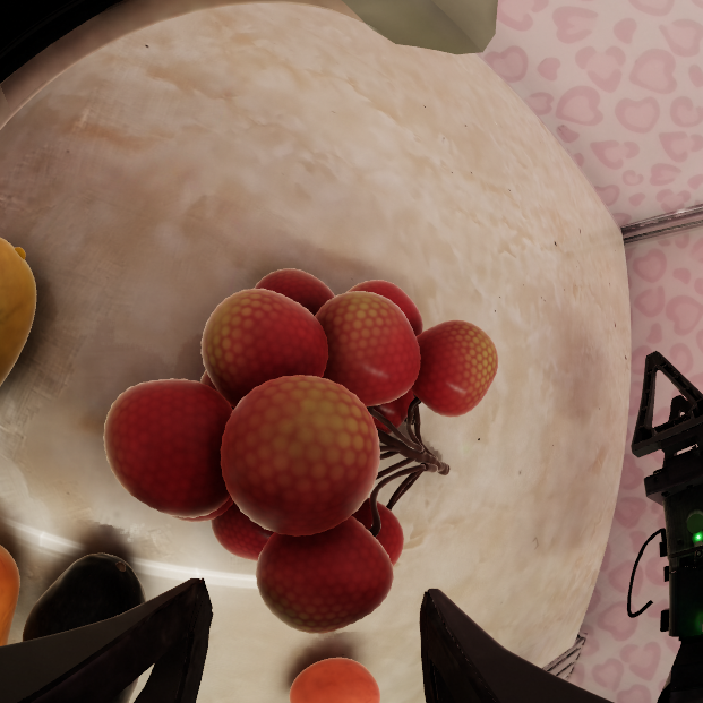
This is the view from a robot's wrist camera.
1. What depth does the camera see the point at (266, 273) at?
16.4 centimetres
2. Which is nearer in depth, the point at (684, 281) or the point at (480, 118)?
The point at (480, 118)
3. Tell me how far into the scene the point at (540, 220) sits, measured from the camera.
31.6 centimetres
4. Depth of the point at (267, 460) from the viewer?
6.4 centimetres
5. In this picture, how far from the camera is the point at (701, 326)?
39.9 centimetres
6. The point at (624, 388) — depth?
42.5 centimetres
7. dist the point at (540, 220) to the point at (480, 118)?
11.8 centimetres
